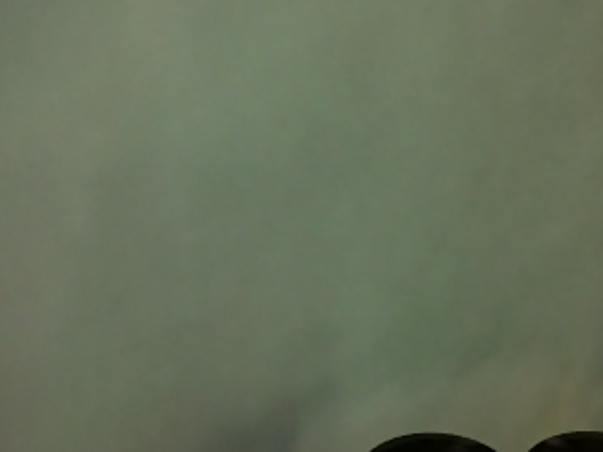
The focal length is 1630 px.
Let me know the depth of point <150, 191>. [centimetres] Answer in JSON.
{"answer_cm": 41.0}
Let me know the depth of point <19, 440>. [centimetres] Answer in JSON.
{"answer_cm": 40.2}
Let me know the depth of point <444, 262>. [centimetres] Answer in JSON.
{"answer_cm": 52.2}
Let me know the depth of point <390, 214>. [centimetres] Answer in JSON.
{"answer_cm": 49.1}
